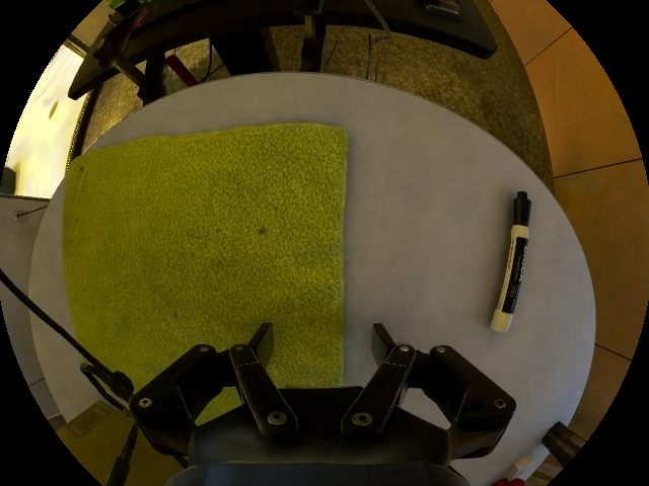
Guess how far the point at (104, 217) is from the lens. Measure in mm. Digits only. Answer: 151
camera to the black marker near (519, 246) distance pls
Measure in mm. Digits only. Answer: 138
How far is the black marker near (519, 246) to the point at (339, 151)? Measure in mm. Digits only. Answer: 164
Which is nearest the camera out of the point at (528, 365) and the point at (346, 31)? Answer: point at (528, 365)
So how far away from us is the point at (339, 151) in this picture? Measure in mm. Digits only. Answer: 147
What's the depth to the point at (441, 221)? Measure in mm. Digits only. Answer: 153
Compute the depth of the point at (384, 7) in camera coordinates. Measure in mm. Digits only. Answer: 127
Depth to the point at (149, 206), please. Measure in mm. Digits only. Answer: 150
